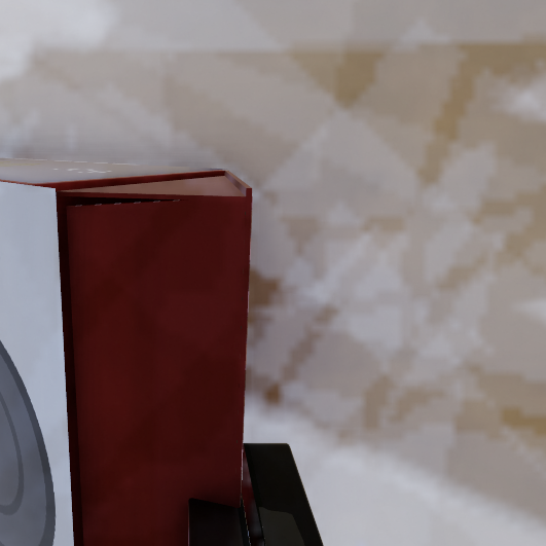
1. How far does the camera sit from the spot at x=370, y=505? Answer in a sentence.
The estimated depth of the spot at x=370, y=505 from the camera is 5.3 inches.
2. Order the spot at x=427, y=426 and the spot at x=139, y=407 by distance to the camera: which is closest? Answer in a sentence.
Of the spot at x=427, y=426 and the spot at x=139, y=407, the one in front from the camera's view is the spot at x=139, y=407.
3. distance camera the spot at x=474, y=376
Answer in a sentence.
In camera coordinates, the spot at x=474, y=376 has a depth of 4.5 inches.
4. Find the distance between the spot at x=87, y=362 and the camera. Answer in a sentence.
The scene depth at the spot at x=87, y=362 is 2.4 inches.
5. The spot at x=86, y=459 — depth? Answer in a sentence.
Relative to the camera, the spot at x=86, y=459 sits at a depth of 2.5 inches.
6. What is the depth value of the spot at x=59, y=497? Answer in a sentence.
The distance from the camera to the spot at x=59, y=497 is 2.4 inches.
